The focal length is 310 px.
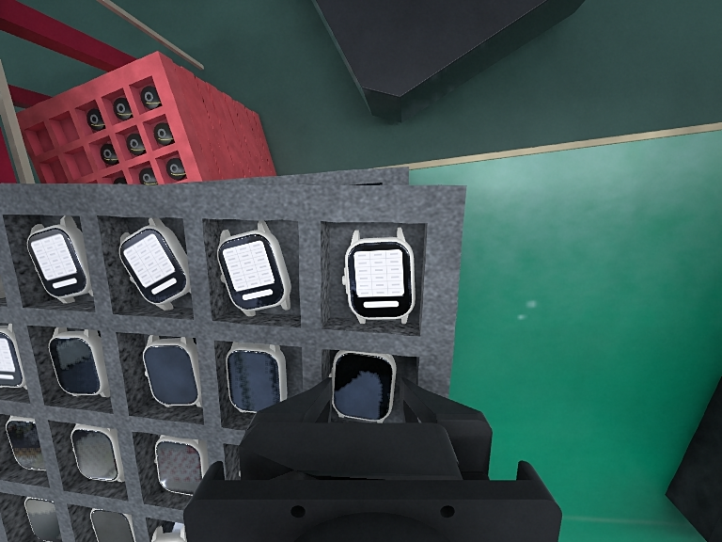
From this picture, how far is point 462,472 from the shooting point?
113mm

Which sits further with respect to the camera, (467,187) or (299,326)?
(467,187)

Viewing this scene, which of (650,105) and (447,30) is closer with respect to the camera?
(447,30)

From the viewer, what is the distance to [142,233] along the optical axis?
0.616 feet

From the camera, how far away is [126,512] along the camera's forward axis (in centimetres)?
22.8

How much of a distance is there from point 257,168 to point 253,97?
270mm

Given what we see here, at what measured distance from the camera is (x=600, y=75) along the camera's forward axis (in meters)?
0.813

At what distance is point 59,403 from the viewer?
221 mm

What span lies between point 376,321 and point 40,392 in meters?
0.244

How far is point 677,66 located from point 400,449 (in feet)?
3.952

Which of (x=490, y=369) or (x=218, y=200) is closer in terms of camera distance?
(x=218, y=200)

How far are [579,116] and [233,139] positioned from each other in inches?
36.55

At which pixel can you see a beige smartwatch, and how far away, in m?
[160,272], 0.191 m

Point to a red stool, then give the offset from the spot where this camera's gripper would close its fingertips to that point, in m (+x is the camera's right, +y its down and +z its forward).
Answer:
(49, 36), offset (-0.574, -0.500, 0.373)

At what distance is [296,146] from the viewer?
964 mm

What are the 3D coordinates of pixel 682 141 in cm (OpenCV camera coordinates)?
(20.4, -8.2, 19.4)

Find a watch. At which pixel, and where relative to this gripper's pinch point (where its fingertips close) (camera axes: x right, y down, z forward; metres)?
[385,261], offset (0.011, -0.077, -0.018)

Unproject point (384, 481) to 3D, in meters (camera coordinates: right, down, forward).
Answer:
(0.007, 0.059, 0.086)

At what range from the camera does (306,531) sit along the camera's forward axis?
0.274 feet

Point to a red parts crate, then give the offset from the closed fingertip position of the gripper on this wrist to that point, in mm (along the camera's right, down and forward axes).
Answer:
[70, 140], offset (-628, -351, 470)

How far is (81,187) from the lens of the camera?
7.05 inches
